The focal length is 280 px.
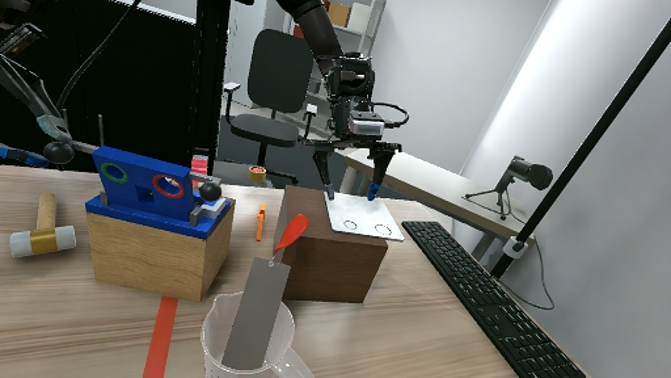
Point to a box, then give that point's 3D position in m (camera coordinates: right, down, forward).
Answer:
[191, 244], at (-0.177, 0.069, 0.344)

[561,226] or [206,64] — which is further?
[561,226]

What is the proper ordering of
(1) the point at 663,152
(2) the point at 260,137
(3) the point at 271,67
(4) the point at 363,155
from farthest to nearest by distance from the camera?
(3) the point at 271,67, (2) the point at 260,137, (4) the point at 363,155, (1) the point at 663,152

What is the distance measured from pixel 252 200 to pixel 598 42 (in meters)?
1.590

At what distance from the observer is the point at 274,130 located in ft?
6.681

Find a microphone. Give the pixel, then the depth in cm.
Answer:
(518, 164), 92.5 cm

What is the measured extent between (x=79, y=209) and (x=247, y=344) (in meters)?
0.408

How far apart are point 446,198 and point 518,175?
0.236 metres

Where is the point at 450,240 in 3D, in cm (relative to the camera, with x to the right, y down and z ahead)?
(29.1, 13.1, 70.7)

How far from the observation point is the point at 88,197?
0.511m

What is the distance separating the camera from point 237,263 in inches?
18.64

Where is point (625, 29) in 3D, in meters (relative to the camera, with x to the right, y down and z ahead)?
(1.062, -0.583, 1.019)

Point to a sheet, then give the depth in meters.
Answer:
[367,222], 0.451 meters

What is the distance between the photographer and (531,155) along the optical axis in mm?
1386

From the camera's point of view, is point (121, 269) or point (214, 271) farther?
point (214, 271)

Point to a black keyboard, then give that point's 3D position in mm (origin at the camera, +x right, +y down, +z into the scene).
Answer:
[519,344], at (310, 261, 468)

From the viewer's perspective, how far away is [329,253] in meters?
0.403

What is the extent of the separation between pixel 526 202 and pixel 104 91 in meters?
1.709

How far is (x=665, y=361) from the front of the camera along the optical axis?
1.390ft

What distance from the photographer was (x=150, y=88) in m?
1.040

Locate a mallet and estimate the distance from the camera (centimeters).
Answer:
(38, 238), 37.3 centimeters

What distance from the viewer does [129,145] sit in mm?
1114
